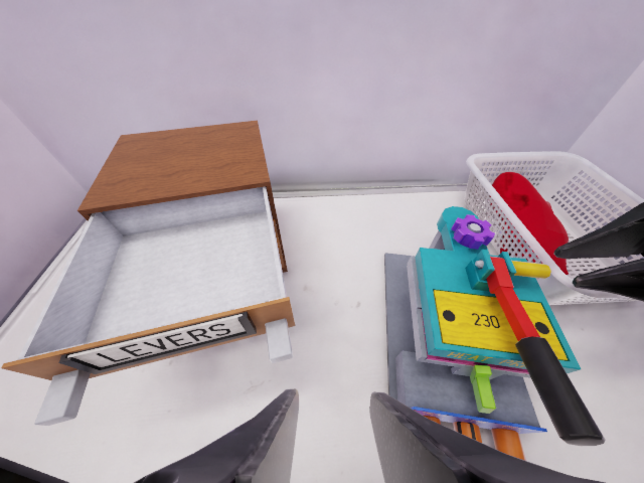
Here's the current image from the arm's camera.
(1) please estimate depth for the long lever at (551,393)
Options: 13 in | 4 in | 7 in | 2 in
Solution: 7 in
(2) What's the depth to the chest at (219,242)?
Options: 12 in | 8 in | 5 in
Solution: 12 in
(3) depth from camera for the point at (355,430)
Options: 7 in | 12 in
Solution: 12 in
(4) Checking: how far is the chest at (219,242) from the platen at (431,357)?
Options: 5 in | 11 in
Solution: 11 in
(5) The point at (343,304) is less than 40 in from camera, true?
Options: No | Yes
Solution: Yes
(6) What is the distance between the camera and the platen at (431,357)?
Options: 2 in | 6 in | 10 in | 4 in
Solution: 10 in
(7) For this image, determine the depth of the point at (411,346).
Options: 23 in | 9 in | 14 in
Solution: 14 in
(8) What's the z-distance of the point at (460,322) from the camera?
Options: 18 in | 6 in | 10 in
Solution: 10 in
